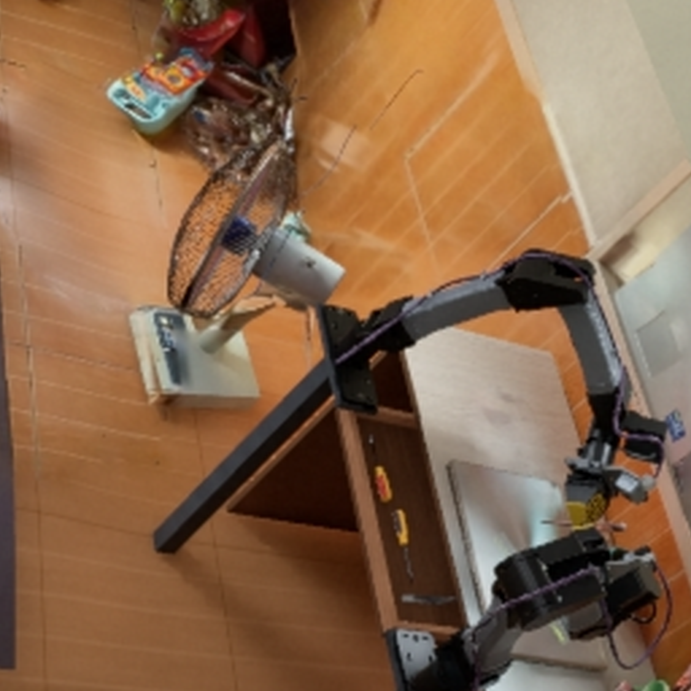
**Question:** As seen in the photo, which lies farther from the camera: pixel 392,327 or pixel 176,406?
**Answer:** pixel 176,406

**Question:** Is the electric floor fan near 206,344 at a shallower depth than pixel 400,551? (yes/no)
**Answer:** no

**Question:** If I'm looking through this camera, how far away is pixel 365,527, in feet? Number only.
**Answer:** 8.7

